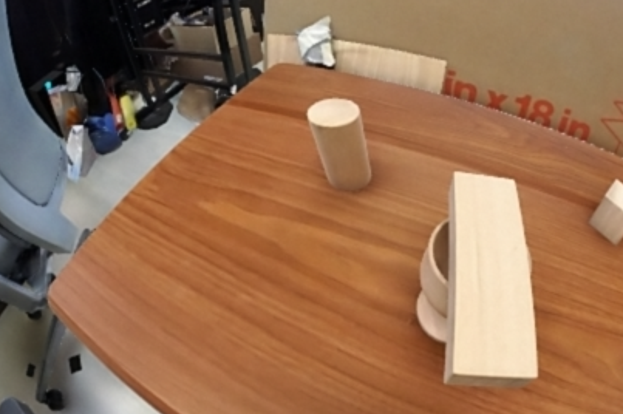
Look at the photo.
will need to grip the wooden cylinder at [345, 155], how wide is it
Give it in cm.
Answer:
3 cm
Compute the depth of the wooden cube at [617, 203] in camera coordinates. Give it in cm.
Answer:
20 cm
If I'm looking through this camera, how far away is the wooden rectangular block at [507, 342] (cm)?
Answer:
11 cm
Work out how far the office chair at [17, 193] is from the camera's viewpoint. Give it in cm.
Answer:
43 cm
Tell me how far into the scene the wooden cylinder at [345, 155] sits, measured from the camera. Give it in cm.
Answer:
21 cm
